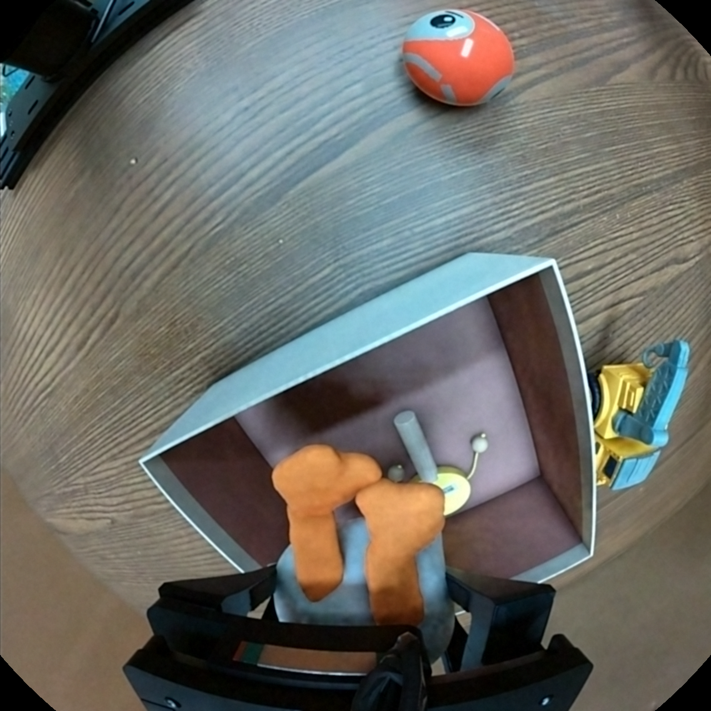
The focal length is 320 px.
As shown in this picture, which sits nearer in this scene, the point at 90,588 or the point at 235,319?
the point at 235,319

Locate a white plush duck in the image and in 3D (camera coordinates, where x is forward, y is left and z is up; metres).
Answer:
(345,559), at (0.098, 0.004, -0.073)

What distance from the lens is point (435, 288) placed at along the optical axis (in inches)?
4.94

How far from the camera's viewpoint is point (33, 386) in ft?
0.726

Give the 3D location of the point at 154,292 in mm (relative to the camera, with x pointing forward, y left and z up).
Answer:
(187, 138, 43)

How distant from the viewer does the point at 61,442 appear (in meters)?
0.242

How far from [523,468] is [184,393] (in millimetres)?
265

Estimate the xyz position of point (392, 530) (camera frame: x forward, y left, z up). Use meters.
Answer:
(0.086, -0.011, -0.053)

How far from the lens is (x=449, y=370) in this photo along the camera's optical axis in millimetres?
194

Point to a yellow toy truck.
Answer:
[635, 391]

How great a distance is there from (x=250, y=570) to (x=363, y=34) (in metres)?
0.331

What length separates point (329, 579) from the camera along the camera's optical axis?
3.51 inches

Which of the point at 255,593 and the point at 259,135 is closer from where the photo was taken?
the point at 255,593

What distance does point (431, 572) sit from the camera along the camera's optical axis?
0.313ft

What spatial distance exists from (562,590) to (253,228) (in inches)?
21.27

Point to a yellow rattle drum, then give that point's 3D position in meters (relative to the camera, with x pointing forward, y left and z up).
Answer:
[453,486], at (0.213, -0.071, -0.095)

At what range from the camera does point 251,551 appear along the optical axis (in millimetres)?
157

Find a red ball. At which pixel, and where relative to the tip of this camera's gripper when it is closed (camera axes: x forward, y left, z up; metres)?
(484, 59), offset (-0.036, -0.057, 0.239)

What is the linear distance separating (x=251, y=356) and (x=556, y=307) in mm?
173

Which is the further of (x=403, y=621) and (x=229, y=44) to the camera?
(x=229, y=44)

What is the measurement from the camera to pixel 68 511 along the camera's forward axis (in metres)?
0.287
